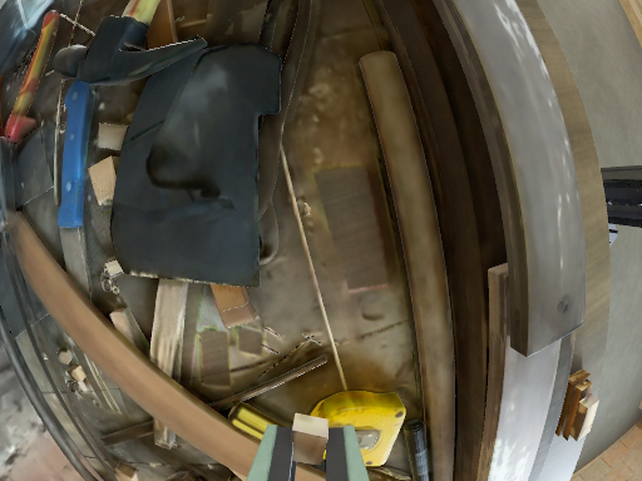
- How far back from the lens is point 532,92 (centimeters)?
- 8.9 centimetres
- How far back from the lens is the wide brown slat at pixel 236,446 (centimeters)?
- 16.9 centimetres
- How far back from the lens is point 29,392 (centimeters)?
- 17.7 centimetres
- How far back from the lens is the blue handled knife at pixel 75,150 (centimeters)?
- 15.2 centimetres
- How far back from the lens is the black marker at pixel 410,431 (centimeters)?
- 17.7 centimetres
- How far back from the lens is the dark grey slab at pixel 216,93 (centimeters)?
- 14.4 centimetres
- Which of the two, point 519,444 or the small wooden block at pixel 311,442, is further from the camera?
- point 519,444
